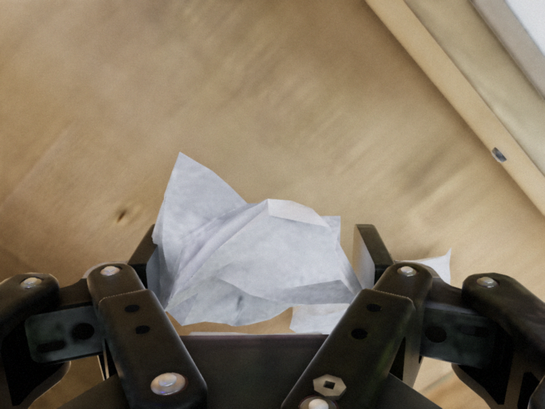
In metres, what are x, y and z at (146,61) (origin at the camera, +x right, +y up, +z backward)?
(-0.056, 0.064, -0.220)

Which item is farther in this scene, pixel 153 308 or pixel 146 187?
pixel 146 187

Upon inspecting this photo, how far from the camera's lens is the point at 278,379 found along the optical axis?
0.09 meters

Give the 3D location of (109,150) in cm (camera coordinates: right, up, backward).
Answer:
(-7.9, 2.6, -23.8)

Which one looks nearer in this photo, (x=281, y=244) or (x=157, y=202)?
(x=281, y=244)

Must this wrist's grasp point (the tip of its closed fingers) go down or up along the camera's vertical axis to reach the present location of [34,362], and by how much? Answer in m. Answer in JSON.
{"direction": "down", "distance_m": 0.026}

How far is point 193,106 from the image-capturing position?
0.749 feet

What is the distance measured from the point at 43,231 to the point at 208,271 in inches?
6.53

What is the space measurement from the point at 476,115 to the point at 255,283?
10.7 cm

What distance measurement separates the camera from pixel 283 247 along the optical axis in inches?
5.05

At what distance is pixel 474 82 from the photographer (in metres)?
0.14

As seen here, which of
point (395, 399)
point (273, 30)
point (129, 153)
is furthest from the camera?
point (129, 153)

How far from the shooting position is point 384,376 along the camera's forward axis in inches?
3.39

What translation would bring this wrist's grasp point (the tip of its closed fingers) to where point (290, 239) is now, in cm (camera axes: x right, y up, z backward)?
(0.8, 0.5, 5.2)

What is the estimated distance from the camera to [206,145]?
237 mm

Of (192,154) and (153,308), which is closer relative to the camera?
(153,308)

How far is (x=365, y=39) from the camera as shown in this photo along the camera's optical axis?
215 mm

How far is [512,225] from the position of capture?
0.26 metres

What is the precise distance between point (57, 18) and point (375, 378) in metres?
0.20

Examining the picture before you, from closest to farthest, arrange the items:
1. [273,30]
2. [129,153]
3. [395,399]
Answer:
1. [395,399]
2. [273,30]
3. [129,153]

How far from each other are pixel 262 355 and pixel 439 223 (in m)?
0.18

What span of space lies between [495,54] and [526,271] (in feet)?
0.57

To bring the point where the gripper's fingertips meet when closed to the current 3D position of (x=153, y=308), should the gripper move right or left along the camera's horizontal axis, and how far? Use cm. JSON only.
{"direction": "left", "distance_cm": 2.1}

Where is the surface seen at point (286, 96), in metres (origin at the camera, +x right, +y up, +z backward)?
(0.006, 0.050, -0.226)

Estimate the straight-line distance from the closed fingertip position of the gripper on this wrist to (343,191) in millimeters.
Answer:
80

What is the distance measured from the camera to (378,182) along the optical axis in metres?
0.24

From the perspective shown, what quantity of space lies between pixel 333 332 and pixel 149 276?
6.5cm
